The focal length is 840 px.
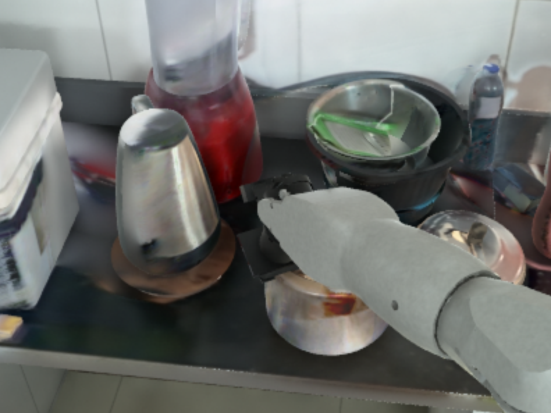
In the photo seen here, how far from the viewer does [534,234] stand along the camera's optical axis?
4.746 feet

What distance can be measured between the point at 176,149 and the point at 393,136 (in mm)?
484

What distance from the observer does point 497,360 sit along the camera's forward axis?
0.687m

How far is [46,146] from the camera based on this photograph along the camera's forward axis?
1.352 metres

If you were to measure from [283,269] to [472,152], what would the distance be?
590 mm

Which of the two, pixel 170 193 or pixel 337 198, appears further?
pixel 170 193

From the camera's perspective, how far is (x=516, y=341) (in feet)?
2.229

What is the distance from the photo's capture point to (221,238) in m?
1.441

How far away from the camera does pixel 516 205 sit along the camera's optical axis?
5.102ft

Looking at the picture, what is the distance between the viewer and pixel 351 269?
0.875 meters

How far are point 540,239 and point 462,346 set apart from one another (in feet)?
2.508

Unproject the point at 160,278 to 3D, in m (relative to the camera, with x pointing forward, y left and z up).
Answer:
(1.375, 0.188, -0.119)

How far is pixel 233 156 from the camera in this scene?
1.503 m

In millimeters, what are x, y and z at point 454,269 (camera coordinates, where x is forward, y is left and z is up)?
(781, -168, -59)

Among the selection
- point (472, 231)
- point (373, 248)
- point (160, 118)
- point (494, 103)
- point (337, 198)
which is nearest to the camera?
point (373, 248)

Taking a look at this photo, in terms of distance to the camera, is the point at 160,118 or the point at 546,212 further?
the point at 546,212

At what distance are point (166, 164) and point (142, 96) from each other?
0.152 metres
